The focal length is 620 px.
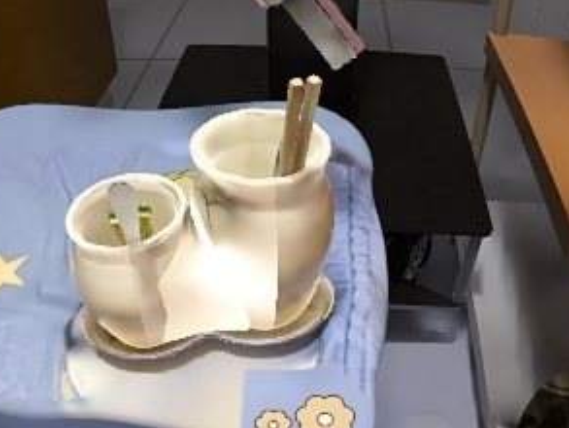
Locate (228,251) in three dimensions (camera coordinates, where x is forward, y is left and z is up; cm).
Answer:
(38.4, 3.5, -2.4)

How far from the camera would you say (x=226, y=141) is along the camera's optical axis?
1.346 ft

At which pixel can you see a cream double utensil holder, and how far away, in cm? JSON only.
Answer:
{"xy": [259, 230], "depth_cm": 37.0}

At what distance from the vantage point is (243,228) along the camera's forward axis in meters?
0.370

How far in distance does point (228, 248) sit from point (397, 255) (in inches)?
28.80

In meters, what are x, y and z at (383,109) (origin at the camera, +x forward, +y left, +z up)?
(1.114, -0.183, 0.190)

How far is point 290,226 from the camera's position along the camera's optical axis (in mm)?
373

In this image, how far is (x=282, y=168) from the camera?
34.9 cm

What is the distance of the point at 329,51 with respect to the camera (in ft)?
1.365

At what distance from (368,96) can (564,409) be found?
0.674 m

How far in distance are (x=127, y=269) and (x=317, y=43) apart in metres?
0.199

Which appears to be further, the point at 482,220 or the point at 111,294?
the point at 482,220

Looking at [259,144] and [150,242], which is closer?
[150,242]

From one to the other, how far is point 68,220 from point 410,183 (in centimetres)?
66.3

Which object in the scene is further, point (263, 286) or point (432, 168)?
point (432, 168)

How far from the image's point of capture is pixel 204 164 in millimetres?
361

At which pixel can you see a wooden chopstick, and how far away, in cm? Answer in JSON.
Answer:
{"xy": [313, 96], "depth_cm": 30.9}

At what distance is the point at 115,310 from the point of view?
1.268ft

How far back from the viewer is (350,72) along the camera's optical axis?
0.958 metres
